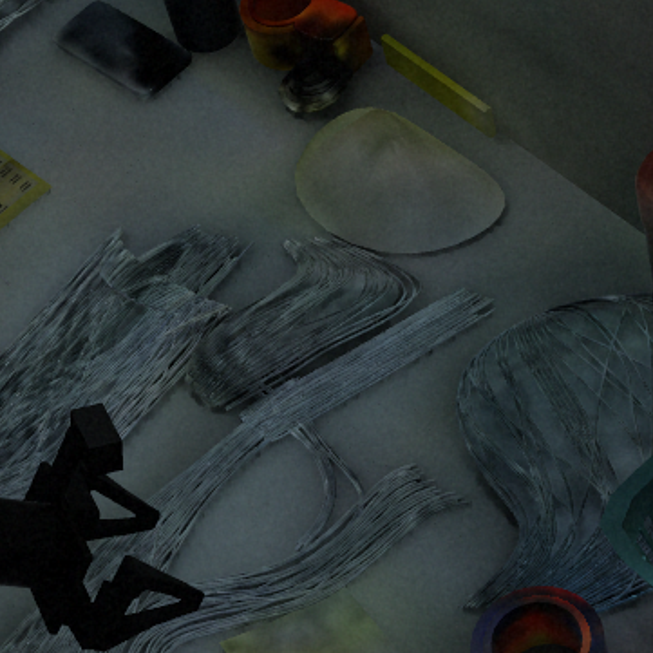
the pale yellow rounded sheet @ <393, 189> depth (from camera): 213 centimetres
pixel <378, 84> distance to camera: 227 centimetres
pixel <355, 163> camera distance: 215 centimetres
estimated depth of pixel <49, 344>: 213 centimetres
